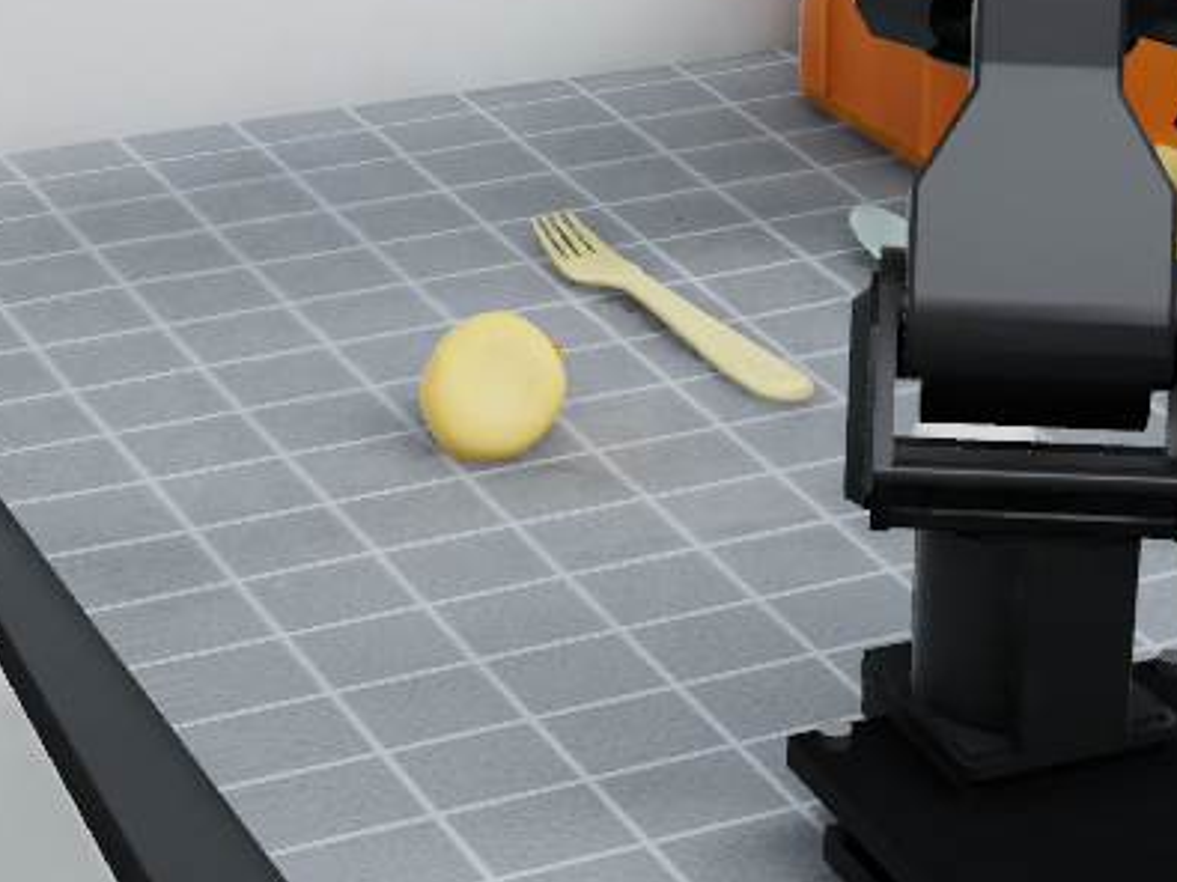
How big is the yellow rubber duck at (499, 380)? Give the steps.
Physical size: about 5.0 cm
Endpoints: (438, 442), (545, 335)
Size in the image = sqrt((545 - 438)^2 + (442 - 335)^2) = 151 px
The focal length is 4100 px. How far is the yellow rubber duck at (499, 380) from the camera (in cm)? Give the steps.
Distance from the camera = focal length * physical size / size in the image = 4100 * 5.0 / 151 = 135.8 cm
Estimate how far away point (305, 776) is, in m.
1.161
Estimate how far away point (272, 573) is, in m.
1.273
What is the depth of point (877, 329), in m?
1.056
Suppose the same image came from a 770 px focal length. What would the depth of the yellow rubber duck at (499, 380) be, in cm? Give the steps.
Distance from the camera = focal length * physical size / size in the image = 770 * 5.0 / 151 = 25.5 cm
